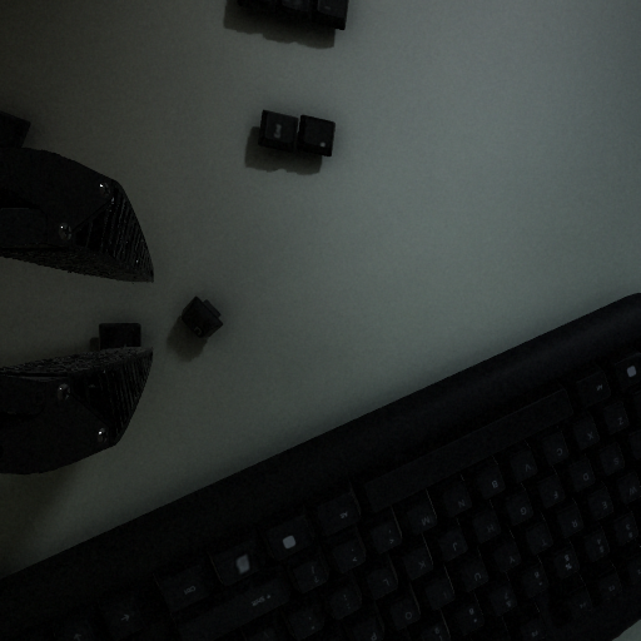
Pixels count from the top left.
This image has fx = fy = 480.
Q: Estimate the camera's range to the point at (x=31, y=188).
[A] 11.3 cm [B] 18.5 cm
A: [A] 11.3 cm
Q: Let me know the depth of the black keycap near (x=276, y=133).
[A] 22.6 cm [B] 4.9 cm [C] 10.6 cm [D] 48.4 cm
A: [A] 22.6 cm
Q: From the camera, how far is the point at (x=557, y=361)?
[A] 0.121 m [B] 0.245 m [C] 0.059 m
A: [B] 0.245 m
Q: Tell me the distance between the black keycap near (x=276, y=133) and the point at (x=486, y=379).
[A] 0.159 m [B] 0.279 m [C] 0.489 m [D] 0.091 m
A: [A] 0.159 m
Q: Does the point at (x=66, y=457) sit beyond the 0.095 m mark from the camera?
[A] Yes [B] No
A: [A] Yes
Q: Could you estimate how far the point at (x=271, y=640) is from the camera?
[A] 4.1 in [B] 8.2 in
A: [B] 8.2 in
